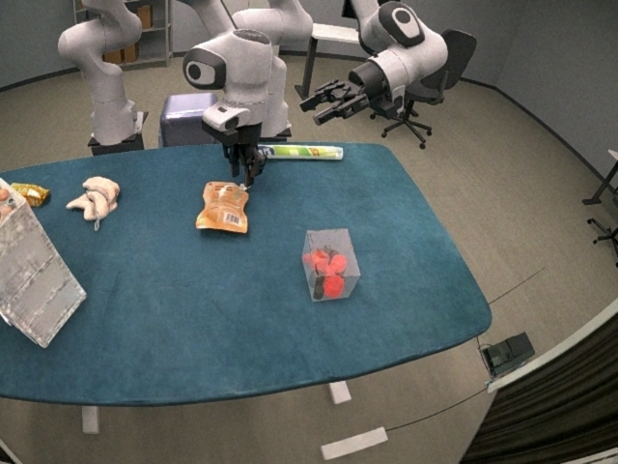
Query: which one closer to camera, the clear box near [334, 273] or the orange spout pouch near [227, 205]? Answer in a sentence.
Result: The clear box is closer.
Query: please estimate depth for the spot at [367, 323]
Tell me briefly.
Result: Depth: 54.7 centimetres.
Query: need distance the clear box near [334, 273] to the orange spout pouch near [227, 205]
Tell me briefly.
Result: 28.6 centimetres
Query: Measure how far the dark boxy equipment near [519, 344] and the pale pink towel near [98, 196] are from each other. Tell me briefly.
Result: Roughly 193.4 centimetres in a straight line.
Query: What's the length of the vector from the spot at [418, 336] to the spot at [367, 323]? Tell me briefly.
Result: Around 10.4 centimetres.
Query: Tell me how far into the scene the pale pink towel near [98, 196] sits, measured from the camera. Answer in a sentence.
Result: The camera is 62.5 centimetres from the pale pink towel near [98, 196].
